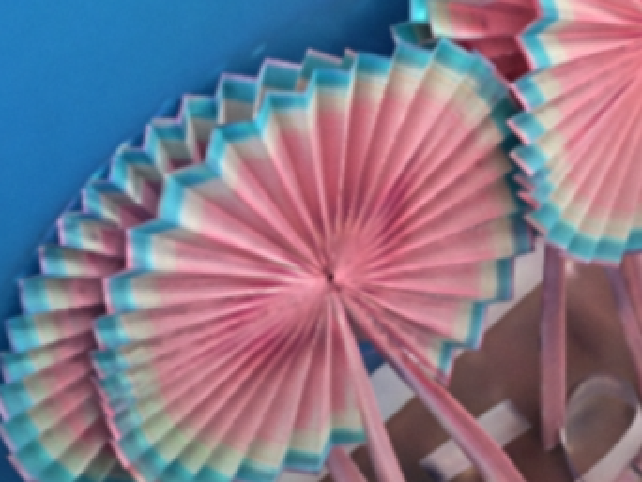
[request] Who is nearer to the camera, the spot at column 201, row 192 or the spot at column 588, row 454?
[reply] Looking at the spot at column 201, row 192 and the spot at column 588, row 454, the camera sits closer to the spot at column 201, row 192.
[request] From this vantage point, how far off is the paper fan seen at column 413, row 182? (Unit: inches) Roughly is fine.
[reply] The estimated depth of the paper fan seen at column 413, row 182 from the camera is 35 inches.
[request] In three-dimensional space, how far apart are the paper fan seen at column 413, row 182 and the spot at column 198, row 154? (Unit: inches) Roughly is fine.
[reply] The 3D distance between the paper fan seen at column 413, row 182 and the spot at column 198, row 154 comes to 3 inches.
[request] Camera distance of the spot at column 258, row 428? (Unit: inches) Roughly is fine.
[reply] Seen from the camera, the spot at column 258, row 428 lies at a depth of 36 inches.
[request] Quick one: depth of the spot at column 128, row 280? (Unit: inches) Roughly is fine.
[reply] The camera sees the spot at column 128, row 280 at a depth of 33 inches.
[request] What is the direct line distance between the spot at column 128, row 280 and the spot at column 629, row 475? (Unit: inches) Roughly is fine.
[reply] Measured in 3D, the distance from the spot at column 128, row 280 to the spot at column 629, row 475 is 11 inches.
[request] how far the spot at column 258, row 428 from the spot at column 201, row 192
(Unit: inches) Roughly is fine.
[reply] Straight-line distance, the spot at column 258, row 428 to the spot at column 201, row 192: 4 inches.
